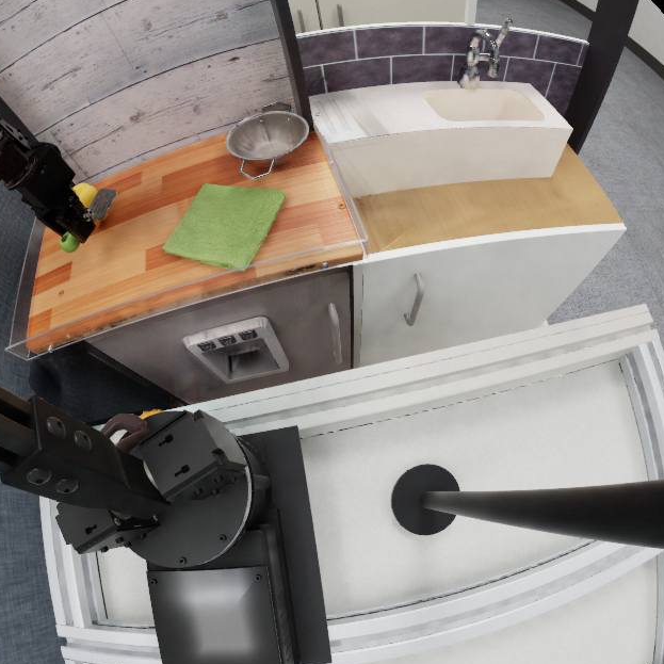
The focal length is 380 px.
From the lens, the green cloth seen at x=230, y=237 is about 36.6 cm away.
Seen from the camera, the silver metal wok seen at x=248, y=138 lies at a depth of 42.4 cm.
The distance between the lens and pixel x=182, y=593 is 18.9 cm.
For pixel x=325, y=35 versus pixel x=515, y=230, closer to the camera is pixel x=325, y=35.
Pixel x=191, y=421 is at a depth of 15.4 cm.
